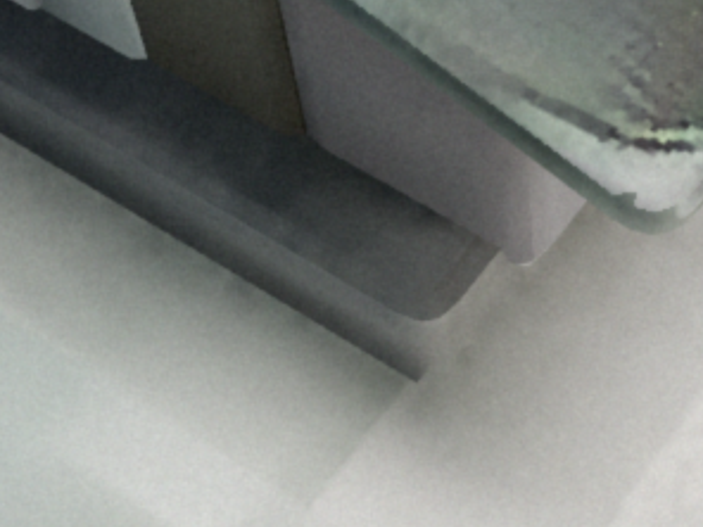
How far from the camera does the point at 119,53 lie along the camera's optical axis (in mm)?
461

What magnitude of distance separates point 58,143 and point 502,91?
15.4 cm

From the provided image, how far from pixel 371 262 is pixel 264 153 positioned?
3.8 centimetres

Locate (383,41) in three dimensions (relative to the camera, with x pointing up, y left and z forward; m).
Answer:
(0.040, -0.006, 0.357)

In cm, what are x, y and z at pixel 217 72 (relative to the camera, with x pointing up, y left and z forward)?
(4.2, 2.9, 44.1)

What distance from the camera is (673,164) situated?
0.329 metres

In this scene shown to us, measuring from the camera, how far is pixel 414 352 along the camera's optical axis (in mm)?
426

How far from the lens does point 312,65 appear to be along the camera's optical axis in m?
0.414

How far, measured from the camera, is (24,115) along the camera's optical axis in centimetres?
46.4

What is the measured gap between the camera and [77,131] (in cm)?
45.5

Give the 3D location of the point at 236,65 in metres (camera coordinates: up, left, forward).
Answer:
(0.043, 0.025, 0.432)

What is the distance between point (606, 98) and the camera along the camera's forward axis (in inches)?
13.28

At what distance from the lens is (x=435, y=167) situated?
1.356 feet

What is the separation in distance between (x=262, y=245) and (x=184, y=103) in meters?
0.040

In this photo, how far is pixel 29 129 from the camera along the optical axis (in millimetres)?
469

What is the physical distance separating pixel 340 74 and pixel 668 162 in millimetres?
99

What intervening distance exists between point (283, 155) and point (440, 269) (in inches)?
1.82

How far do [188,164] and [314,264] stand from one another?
38 mm
